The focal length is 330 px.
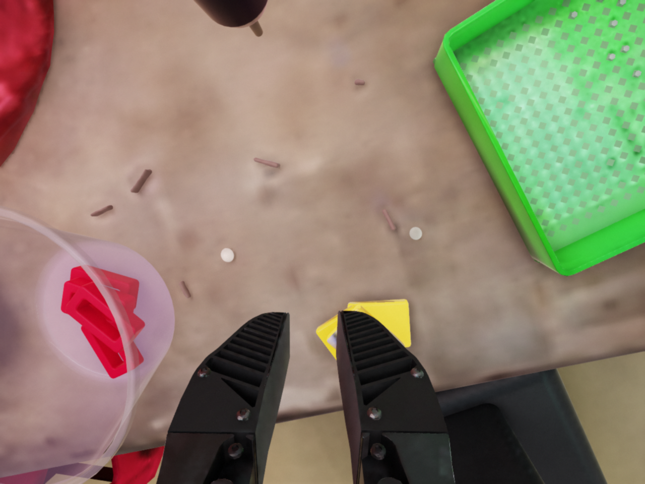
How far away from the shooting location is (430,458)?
0.254ft

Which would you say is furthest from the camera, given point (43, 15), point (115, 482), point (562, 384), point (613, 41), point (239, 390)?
point (115, 482)

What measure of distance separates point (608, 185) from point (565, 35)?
3.41 inches

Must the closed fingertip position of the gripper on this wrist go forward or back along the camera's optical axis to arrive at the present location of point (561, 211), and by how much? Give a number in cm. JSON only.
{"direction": "forward", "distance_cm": 5.1}

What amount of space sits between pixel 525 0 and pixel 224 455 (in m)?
0.239

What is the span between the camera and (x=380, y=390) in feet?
0.327

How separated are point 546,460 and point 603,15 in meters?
0.878

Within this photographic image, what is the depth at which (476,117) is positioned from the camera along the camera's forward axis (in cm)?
17.2

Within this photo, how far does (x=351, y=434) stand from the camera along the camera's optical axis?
4.12 inches

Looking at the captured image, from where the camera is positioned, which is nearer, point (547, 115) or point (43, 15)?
point (547, 115)

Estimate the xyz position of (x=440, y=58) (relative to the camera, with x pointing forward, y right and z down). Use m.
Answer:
(0.179, 0.064, -0.099)

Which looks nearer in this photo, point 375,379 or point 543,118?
point 375,379

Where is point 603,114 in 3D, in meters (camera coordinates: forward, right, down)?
(0.185, 0.157, -0.071)

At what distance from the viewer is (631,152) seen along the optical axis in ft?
0.611

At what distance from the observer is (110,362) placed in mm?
245

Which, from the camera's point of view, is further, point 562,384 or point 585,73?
point 562,384

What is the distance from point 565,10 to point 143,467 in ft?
4.437

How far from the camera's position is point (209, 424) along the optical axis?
3.38 inches

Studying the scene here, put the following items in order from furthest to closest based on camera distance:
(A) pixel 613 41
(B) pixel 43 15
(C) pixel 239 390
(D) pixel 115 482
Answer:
1. (D) pixel 115 482
2. (B) pixel 43 15
3. (A) pixel 613 41
4. (C) pixel 239 390

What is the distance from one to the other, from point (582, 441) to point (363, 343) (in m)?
0.902

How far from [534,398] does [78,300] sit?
83.4 cm

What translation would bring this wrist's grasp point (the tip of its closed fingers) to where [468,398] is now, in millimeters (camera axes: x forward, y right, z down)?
(583, 324, 304)

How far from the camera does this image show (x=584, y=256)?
0.180 metres

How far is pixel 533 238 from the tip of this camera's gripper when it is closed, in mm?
134

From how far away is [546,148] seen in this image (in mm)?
191

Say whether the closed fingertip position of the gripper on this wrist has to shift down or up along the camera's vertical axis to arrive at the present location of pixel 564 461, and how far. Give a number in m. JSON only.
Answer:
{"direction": "down", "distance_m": 0.437}

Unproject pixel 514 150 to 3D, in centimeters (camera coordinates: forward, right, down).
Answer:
(19.4, 11.2, -5.3)
